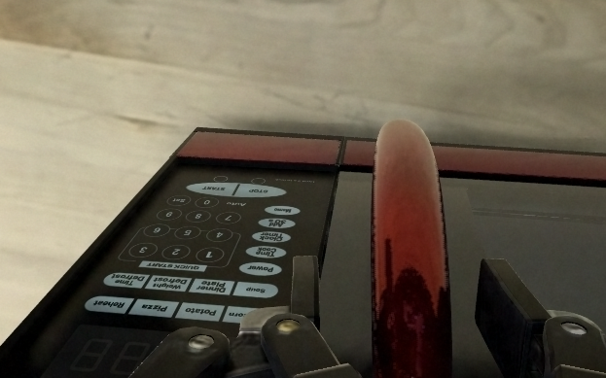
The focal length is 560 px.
Question: What's the depth to the spot at [273, 178]? [mm]
Answer: 312 mm

Question: Looking at this photo, what's the depth of the spot at [221, 12]? [mm]
Answer: 366 mm

Question: The spot at [492, 324] and the spot at [289, 294]: how much farther off is the second one? [mm]
Answer: 67 mm

Question: Is it more than 500 mm from the camera to the spot at [275, 288]? Write 1 for yes and 0 for no.
Answer: 0

Question: Any idea how far the spot at [273, 178] is from the spot at [275, 288]? [mm]
Answer: 102 mm

Question: The spot at [408, 69] — depth? [mm]
Answer: 364 mm

Question: Looking at this photo, what's the depth of the spot at [535, 49]? [mm]
Answer: 348 mm

